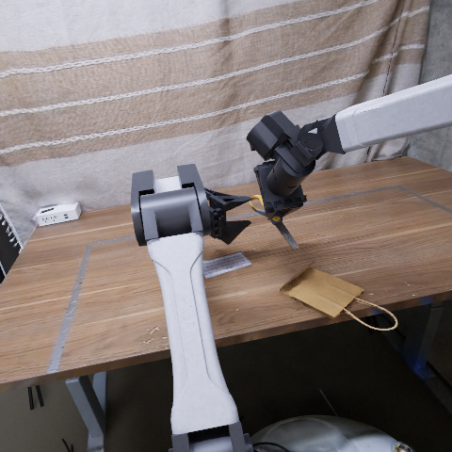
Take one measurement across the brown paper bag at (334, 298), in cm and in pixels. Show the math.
Physical size ~ 20.7 cm
Edges: (295, 275), (388, 330)
Size in the image = sqrt((388 - 295)**2 + (330 - 275)**2) = 108 px
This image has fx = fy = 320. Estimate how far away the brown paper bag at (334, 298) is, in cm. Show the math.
Distance from the camera = focal length * physical size / size in the image = 320 * 20.7 / 108 = 61.3 cm
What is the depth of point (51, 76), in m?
0.995
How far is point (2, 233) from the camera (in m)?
1.291
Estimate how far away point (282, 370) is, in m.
1.475
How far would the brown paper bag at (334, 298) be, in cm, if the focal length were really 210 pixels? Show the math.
Distance from the camera = focal length * physical size / size in the image = 210 * 20.7 / 108 = 40.2 cm
